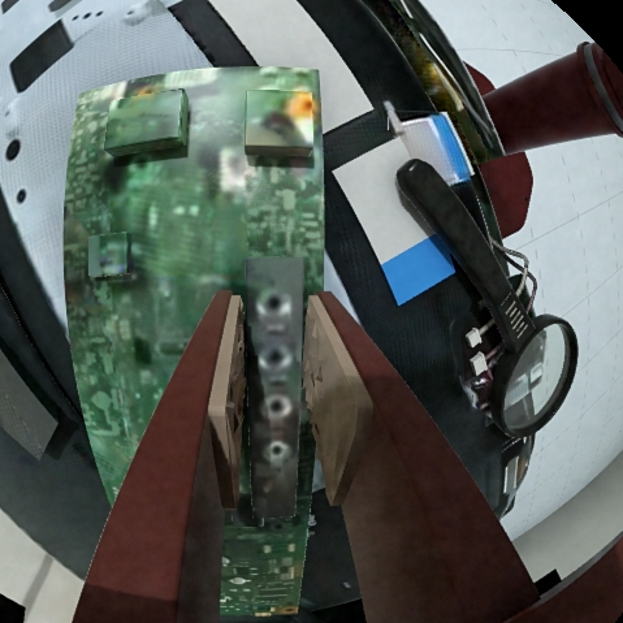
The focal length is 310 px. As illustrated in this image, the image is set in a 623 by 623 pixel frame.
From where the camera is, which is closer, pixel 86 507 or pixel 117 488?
pixel 117 488

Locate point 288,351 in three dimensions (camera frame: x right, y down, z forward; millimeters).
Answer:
(-5, 9, 71)

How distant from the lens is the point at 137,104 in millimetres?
61

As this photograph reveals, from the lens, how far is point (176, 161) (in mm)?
72

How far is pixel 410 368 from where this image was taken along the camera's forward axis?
136 millimetres

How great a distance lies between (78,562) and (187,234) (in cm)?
27.3

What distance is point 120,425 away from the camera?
7.8cm

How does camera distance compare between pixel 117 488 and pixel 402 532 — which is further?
pixel 117 488

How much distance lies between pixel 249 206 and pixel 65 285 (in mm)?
60

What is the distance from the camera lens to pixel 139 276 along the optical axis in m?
0.074

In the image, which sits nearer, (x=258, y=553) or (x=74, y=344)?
(x=74, y=344)

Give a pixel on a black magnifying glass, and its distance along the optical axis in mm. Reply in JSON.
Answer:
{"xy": [518, 386], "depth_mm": 141}

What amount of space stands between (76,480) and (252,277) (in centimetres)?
16.1

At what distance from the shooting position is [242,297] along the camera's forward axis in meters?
0.080

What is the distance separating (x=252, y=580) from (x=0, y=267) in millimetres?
195

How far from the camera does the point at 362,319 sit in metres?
0.127

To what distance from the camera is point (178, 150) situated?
72 mm

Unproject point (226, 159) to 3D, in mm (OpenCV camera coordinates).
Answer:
(-22, -42, 74)
